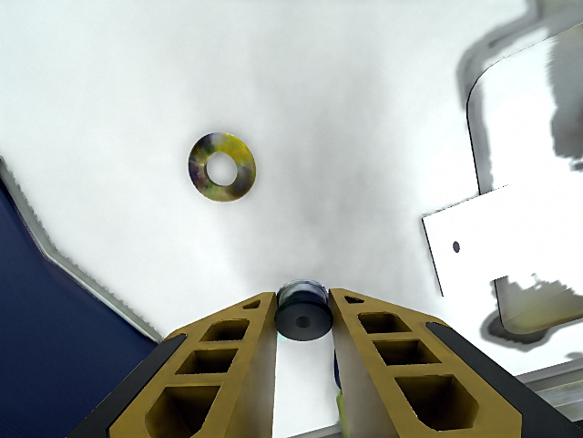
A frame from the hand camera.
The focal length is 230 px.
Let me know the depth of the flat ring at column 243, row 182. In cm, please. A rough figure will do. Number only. 12
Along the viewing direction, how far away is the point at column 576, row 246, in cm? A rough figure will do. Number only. 14
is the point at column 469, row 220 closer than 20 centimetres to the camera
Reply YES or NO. YES.
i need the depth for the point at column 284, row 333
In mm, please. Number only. 87
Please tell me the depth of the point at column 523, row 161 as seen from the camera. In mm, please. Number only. 121
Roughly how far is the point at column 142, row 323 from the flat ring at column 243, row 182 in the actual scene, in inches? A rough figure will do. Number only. 5
